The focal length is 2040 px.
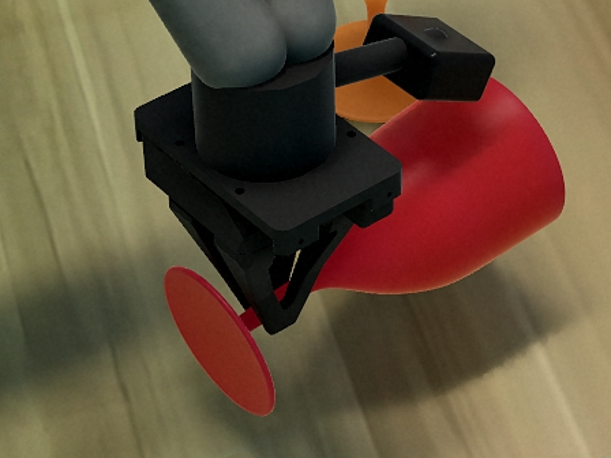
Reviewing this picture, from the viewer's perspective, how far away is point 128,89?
107.8cm

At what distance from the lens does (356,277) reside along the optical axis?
2.931 feet

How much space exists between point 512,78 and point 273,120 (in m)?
0.314

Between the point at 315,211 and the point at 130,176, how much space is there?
0.262m

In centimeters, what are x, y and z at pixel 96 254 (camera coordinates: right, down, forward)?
(-10.3, 1.2, 100.6)

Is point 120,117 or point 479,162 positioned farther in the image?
point 120,117

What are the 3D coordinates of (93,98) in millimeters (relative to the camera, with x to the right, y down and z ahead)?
(-111, -68, 1074)

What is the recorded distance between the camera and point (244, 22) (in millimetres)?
771

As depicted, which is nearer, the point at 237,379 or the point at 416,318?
the point at 237,379

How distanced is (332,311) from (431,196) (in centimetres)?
11.8

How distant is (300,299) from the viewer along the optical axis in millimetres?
883

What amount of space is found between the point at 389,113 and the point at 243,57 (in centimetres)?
29.2

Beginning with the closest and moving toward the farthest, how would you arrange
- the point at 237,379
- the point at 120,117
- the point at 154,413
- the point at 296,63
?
the point at 296,63 < the point at 237,379 < the point at 154,413 < the point at 120,117

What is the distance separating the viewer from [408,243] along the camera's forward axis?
0.885 metres

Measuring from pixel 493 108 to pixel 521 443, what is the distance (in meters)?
0.154

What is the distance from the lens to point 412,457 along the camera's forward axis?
924 millimetres

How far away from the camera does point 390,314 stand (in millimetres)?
977

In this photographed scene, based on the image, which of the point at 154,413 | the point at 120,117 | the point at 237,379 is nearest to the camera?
the point at 237,379

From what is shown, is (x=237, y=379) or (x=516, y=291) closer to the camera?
(x=237, y=379)

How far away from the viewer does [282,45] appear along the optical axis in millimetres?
782

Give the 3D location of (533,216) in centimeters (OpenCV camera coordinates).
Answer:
(10.2, -0.6, 91.1)

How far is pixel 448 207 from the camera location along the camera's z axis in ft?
2.902

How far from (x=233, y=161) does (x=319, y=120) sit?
1.48 inches
